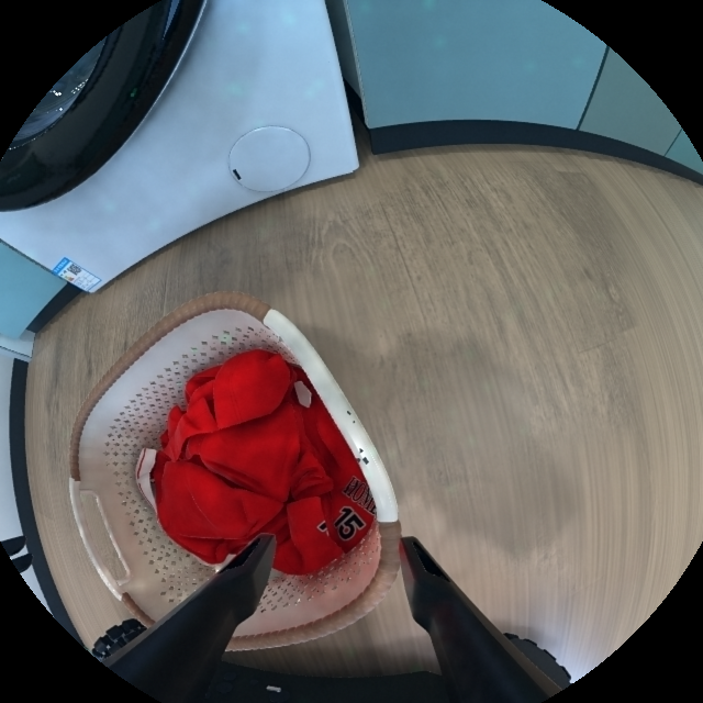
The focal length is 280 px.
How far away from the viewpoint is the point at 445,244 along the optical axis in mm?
308

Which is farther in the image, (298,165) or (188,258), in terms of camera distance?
(188,258)

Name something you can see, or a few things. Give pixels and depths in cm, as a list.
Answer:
- laundry basket [235,313]: 17.6 cm
- washing machine filter cover [286,152]: 28.4 cm
- red clothing [254,437]: 20.9 cm

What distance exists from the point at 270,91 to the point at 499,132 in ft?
1.264

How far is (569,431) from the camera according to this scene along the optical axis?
228 millimetres

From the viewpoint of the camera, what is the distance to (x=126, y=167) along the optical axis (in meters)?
0.212

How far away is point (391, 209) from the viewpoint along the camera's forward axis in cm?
33.4

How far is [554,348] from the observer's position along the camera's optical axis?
10.03 inches

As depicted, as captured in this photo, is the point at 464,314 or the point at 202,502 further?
the point at 464,314

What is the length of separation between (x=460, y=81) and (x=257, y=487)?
512mm

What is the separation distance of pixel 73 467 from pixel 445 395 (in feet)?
1.267

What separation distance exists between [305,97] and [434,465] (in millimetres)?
424

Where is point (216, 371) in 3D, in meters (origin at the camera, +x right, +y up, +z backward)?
(-0.120, -0.018, -0.225)

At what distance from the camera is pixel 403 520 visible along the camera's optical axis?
0.236 m

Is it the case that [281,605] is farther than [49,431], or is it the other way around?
[49,431]

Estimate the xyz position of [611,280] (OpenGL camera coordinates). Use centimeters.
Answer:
(37.2, 10.1, -26.0)

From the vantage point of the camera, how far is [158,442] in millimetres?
269

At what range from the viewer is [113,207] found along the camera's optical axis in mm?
255
